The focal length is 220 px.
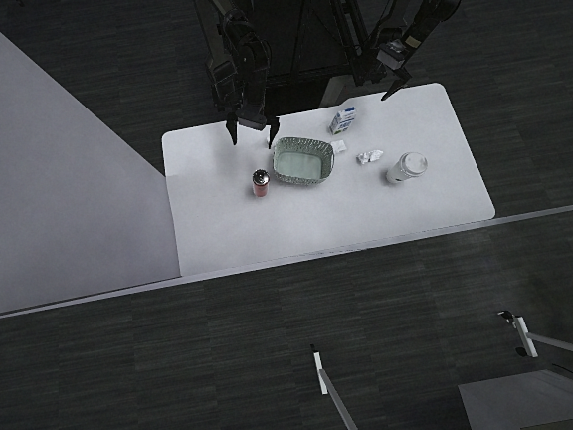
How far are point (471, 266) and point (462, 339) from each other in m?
0.48

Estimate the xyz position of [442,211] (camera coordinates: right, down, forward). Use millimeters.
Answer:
(568, -13, 949)

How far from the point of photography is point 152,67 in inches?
68.54

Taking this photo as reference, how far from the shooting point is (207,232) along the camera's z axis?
0.82 metres

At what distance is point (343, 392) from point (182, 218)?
1462mm

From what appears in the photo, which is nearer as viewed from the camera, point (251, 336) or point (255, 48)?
point (255, 48)

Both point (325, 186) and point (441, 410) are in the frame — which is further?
point (441, 410)

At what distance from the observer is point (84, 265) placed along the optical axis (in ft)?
1.11

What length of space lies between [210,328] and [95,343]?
76.4 cm

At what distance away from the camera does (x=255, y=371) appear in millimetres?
1406

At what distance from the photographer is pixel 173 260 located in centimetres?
73.3

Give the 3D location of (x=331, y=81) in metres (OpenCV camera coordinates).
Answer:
(0.193, -0.619, 1.082)

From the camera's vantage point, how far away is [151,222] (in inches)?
24.55

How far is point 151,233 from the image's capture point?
2.001 ft

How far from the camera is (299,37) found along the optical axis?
0.80 metres

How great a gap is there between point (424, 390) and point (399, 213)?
1.30 meters

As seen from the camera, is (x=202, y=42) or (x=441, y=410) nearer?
(x=441, y=410)
